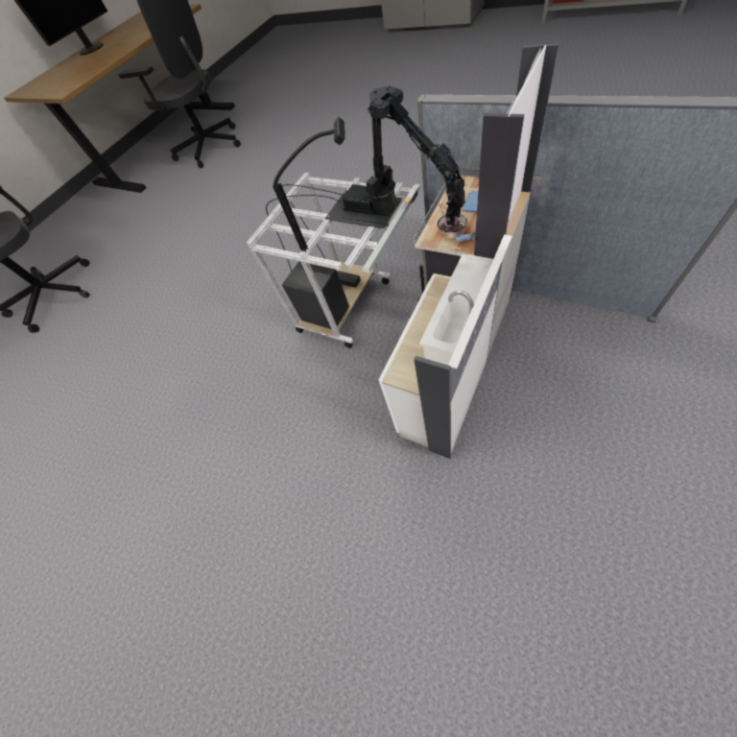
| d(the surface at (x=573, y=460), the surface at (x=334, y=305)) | 1.17 m |
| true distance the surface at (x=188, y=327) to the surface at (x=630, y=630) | 2.34 m |
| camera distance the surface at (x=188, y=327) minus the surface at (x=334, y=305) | 0.42 m |
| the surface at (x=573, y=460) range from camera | 1.36 m |
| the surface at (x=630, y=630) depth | 1.09 m |
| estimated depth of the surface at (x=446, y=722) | 1.07 m |
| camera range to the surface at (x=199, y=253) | 2.48 m |
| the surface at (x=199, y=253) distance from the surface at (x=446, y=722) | 2.67 m |
